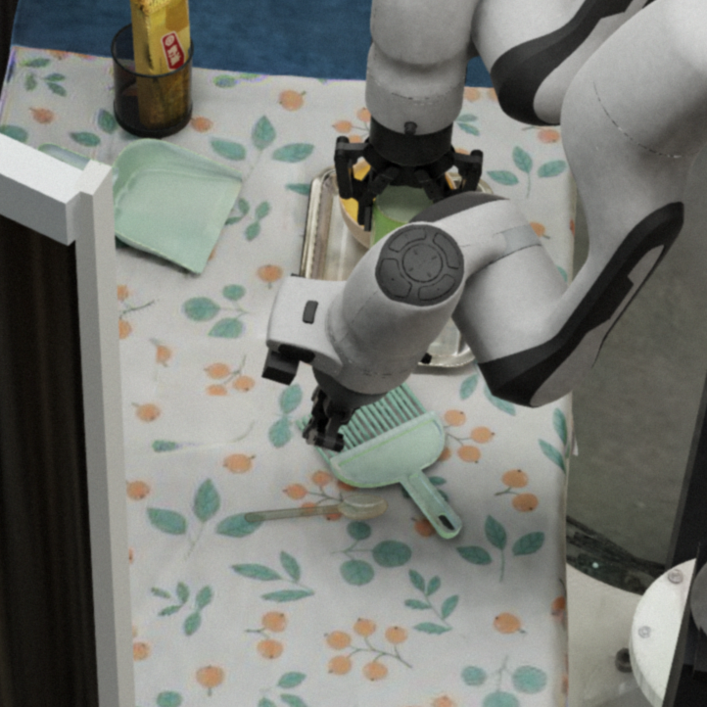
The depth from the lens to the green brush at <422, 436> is 2.73 metres.
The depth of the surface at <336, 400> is 2.48 metres.
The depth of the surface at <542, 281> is 2.36 metres.
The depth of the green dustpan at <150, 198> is 2.91 metres.
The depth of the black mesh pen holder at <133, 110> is 2.94 metres.
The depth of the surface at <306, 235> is 2.87 metres.
